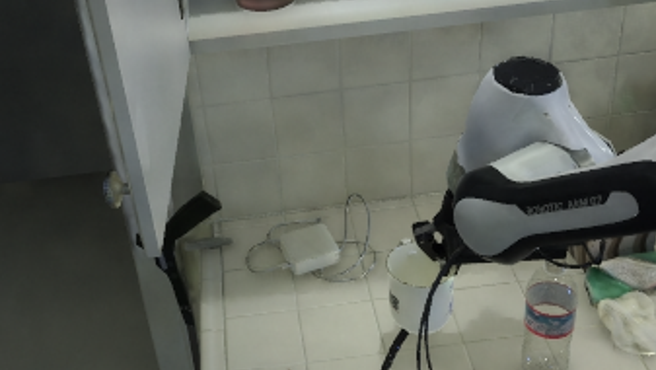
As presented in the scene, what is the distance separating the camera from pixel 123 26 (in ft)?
2.204

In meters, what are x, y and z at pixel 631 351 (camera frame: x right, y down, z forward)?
(0.408, 0.225, 1.250)

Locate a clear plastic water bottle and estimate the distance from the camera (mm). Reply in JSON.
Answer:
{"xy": [555, 306], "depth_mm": 1120}

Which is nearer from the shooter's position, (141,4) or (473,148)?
(141,4)

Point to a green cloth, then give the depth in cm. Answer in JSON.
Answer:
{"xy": [635, 277], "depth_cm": 135.0}

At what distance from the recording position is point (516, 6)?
1076 millimetres

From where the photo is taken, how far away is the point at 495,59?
144.8 cm

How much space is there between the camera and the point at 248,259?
1.460 metres

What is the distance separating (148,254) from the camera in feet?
2.436

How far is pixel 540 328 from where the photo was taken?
3.762ft

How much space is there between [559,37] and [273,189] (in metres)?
0.519

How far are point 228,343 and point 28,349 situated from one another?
1.528 metres

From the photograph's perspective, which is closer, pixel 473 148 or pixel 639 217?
pixel 639 217

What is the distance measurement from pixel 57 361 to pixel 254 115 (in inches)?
56.95

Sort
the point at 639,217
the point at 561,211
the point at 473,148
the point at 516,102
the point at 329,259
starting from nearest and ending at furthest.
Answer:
the point at 639,217
the point at 561,211
the point at 516,102
the point at 473,148
the point at 329,259

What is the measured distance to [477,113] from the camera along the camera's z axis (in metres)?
0.956

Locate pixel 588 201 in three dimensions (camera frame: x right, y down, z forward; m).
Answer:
(0.219, 0.014, 0.779)

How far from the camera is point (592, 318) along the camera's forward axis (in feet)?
4.297

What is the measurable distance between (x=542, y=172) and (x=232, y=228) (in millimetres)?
748
